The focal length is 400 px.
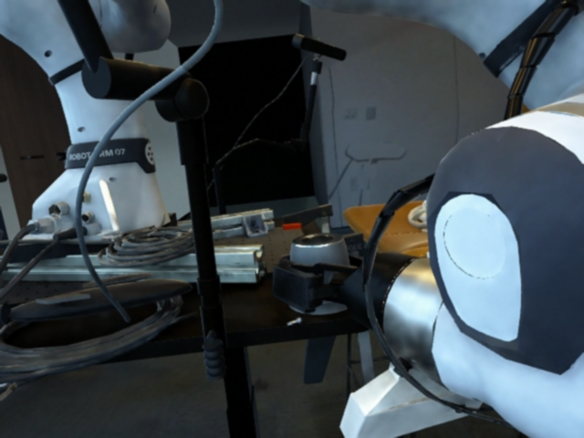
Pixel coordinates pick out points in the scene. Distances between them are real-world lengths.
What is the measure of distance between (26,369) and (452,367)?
0.34 metres

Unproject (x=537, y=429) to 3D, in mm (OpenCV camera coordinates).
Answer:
(117, 101, 193)

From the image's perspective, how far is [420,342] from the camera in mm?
254

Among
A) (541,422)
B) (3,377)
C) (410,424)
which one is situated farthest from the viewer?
(3,377)

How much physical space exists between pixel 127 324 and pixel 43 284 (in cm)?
24.1

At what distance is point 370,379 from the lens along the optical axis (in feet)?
1.92

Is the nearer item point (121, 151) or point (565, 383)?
point (565, 383)

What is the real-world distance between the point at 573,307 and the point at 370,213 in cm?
82.5

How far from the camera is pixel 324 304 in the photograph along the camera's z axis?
0.41 m

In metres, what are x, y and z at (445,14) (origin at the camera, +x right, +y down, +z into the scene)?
(0.105, -0.139, 0.273)

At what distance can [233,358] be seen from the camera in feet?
2.26

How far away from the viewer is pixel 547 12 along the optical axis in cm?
23.5

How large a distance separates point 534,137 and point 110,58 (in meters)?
0.25

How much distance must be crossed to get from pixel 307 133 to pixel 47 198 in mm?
609

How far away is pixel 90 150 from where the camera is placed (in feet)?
1.91

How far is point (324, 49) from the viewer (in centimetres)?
102.5

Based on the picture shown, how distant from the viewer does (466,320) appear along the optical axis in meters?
0.20

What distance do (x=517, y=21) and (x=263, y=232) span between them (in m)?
0.58

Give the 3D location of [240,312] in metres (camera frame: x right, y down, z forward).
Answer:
(-0.057, 0.103, 0.444)

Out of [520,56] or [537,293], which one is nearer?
[537,293]

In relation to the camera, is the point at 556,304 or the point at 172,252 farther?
the point at 172,252

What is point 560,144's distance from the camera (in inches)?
6.08

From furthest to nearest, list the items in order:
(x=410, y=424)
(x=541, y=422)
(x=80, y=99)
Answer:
(x=80, y=99) → (x=410, y=424) → (x=541, y=422)
